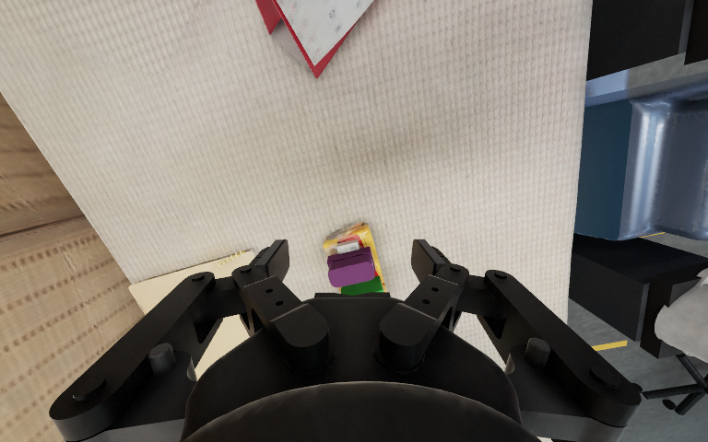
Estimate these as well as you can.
Input: I'd like to know which is nearer the camera: pixel (438, 30) or pixel (676, 213).
Output: pixel (438, 30)
Input: How far away from the viewer does the purple block at (347, 273) sit? Roughly is fine.
Output: 11 in
Input: Measure the straight-line distance from pixel (505, 249) to the purple block at (347, 273). Roughly is fine.
Output: 11 in
